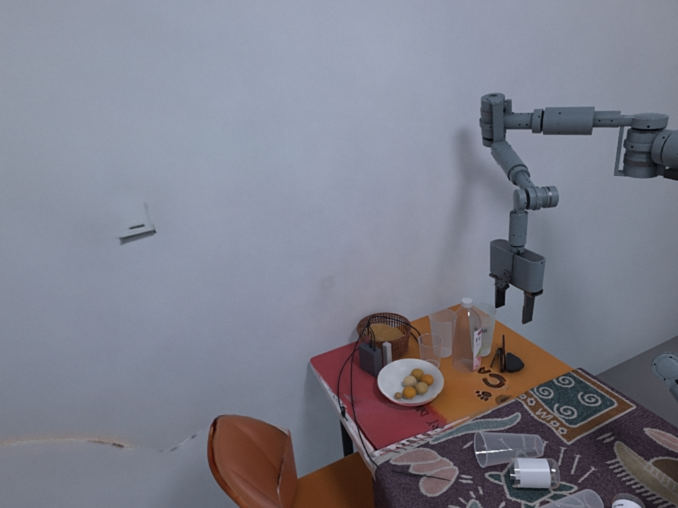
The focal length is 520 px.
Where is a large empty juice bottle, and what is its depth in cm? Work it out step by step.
Location: (461, 354)
Edge pixels: (451, 339), (481, 339)
Span in pixels = 481 - 451 = 30 px
Physical span ~ 8.3 cm
Distance from the camera = focal length * physical span / span in pixels = 520 * 8.3 / 30 = 143.9 cm
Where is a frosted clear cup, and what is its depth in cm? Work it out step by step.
Location: (492, 443)
Edge pixels: (474, 450), (540, 437)
Span in pixels = sqrt((540 - 474)**2 + (450 - 437)**2) = 67 px
Physical span ~ 15.3 cm
Distance from the camera = focal length * physical span / span in pixels = 520 * 15.3 / 67 = 118.7 cm
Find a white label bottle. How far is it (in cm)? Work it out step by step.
Location: (545, 474)
Edge pixels: (509, 472), (559, 473)
Span in pixels = sqrt((559 - 509)**2 + (473 - 472)**2) = 50 px
Physical span ~ 10.9 cm
Distance from the camera = focal length * physical span / span in pixels = 520 * 10.9 / 50 = 113.4 cm
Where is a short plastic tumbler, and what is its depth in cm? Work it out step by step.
Location: (428, 350)
Edge pixels: (428, 361), (430, 333)
Span in pixels = sqrt((430 - 428)**2 + (361 - 333)**2) = 28 px
Physical span ~ 8.7 cm
Distance from the camera = focal length * physical span / span in pixels = 520 * 8.7 / 28 = 161.6 cm
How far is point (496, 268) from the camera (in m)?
1.334
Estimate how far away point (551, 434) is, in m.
1.257
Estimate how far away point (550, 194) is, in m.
1.199
